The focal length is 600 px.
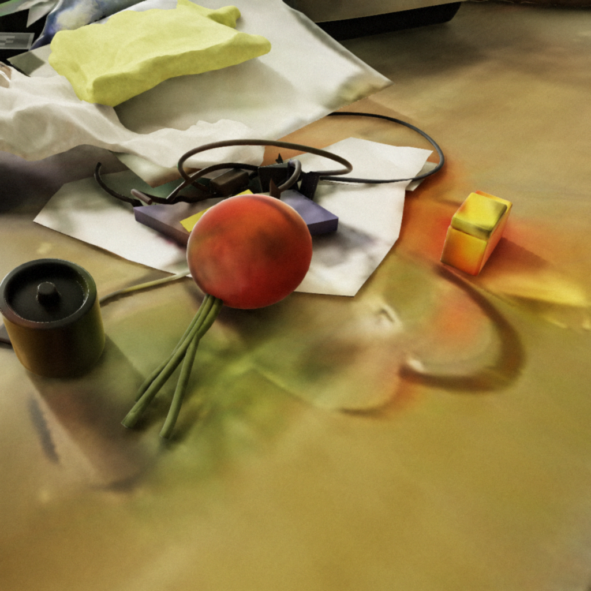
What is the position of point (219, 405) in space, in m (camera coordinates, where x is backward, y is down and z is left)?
(-0.355, 0.065, 0.045)

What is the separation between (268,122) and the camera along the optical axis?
544mm

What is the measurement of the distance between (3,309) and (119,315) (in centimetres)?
8.4

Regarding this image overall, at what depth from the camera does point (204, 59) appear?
54.3cm

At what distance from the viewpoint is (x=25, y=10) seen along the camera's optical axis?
0.68 m

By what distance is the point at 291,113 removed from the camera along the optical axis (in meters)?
0.56

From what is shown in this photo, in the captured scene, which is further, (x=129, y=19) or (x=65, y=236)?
(x=129, y=19)

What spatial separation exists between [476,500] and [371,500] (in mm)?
56

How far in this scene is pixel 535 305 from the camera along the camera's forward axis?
1.383 feet

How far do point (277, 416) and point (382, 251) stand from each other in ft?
0.55

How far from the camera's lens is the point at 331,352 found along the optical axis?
15.20 inches

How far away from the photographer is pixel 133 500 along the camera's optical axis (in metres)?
0.31

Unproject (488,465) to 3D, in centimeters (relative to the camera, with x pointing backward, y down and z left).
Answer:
(-33.1, 9.4, -10.7)

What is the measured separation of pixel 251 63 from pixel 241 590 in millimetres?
485

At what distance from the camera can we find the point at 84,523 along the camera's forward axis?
0.30 metres

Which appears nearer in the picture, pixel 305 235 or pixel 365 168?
pixel 305 235

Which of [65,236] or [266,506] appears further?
[65,236]

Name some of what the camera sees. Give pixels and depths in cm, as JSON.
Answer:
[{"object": "short dark cylinder", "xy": [30, 311], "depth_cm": 34.2}, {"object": "yellow cloth", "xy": [197, 34], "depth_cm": 56.5}, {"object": "red ball", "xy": [227, 254], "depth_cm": 36.6}]
